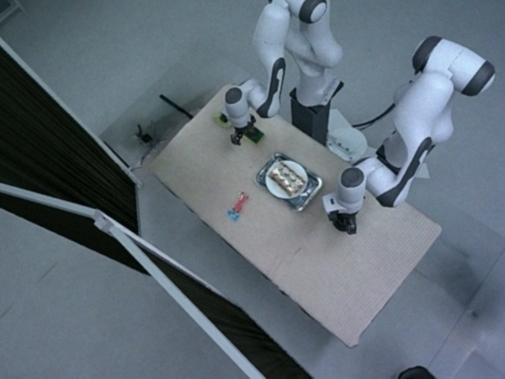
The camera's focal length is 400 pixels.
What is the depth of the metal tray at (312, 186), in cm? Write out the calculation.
Physical size ≈ 26.3 cm
Opposite edges: (265, 164), (312, 197)
Size in the image = √((312 - 265)² + (197 - 164)²) = 57 px
Distance from the camera = focal length × physical size / size in the image = 400 × 26.3 / 57 = 184.6 cm
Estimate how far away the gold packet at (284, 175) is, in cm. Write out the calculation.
Physical size ≈ 15.2 cm
Opposite edges: (275, 166), (299, 189)
Size in the image = √((299 - 275)² + (189 - 166)²) = 33 px
Distance from the camera = focal length × physical size / size in the image = 400 × 15.2 / 33 = 184.2 cm
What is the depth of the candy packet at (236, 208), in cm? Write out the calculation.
Physical size ≈ 12.4 cm
Opposite edges: (231, 217), (245, 194)
Size in the image = √((245 - 231)² + (217 - 194)²) = 27 px
Distance from the camera = focal length × physical size / size in the image = 400 × 12.4 / 27 = 183.7 cm
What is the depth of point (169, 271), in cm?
90.2
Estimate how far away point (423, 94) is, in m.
1.081
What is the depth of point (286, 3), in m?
1.313
